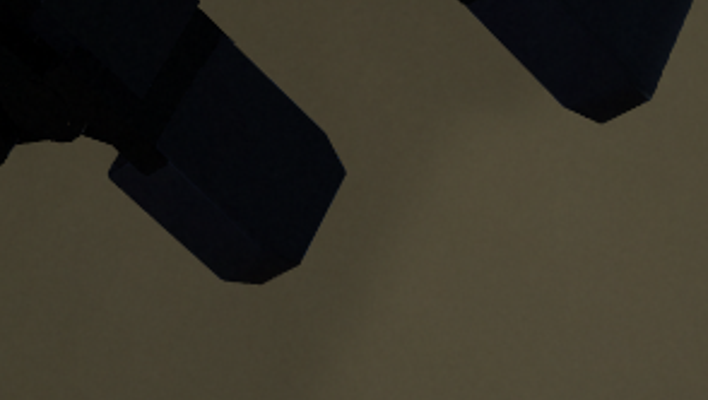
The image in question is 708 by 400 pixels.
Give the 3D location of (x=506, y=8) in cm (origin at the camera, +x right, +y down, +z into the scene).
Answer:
(1.3, -1.7, 25.6)

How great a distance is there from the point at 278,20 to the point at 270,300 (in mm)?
56

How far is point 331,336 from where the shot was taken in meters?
0.454

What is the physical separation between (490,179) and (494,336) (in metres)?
0.031

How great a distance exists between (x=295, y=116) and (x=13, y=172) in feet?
0.527

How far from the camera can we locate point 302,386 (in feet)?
1.467

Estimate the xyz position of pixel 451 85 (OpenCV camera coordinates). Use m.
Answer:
(0.016, -0.019, 0.491)

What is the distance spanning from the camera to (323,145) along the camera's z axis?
0.994ft

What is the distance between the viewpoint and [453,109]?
0.488m

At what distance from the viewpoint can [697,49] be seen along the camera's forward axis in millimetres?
511

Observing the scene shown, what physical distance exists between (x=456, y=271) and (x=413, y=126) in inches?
1.12

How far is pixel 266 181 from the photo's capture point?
0.970 feet

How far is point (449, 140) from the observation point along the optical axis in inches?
19.04

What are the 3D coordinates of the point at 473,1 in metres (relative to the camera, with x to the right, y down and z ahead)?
(0.010, -0.017, 0.257)

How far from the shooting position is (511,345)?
18.22 inches

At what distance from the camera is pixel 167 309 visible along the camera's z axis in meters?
0.449
